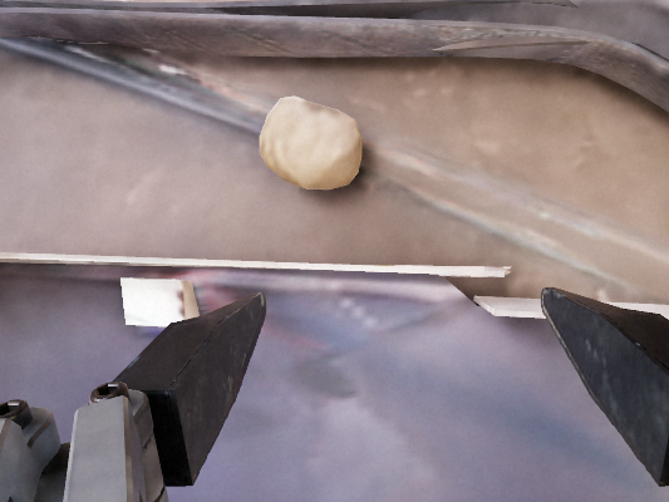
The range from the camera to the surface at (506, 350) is 21.9 cm.
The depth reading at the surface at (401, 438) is 21.2 cm.
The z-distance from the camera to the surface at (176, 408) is 7.7 cm.
